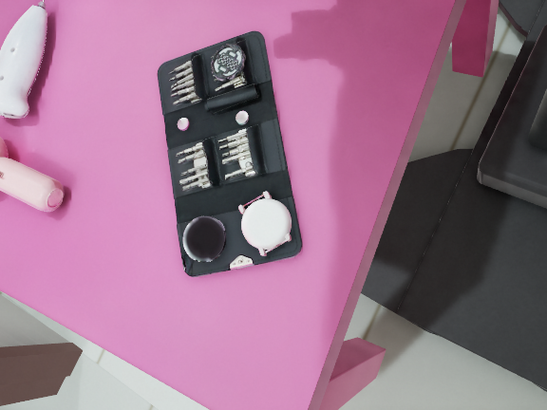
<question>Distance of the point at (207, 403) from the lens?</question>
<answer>0.443 meters.</answer>
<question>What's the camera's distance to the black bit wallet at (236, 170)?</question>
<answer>0.468 meters.</answer>
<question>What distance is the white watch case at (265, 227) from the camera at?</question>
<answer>0.441 meters.</answer>
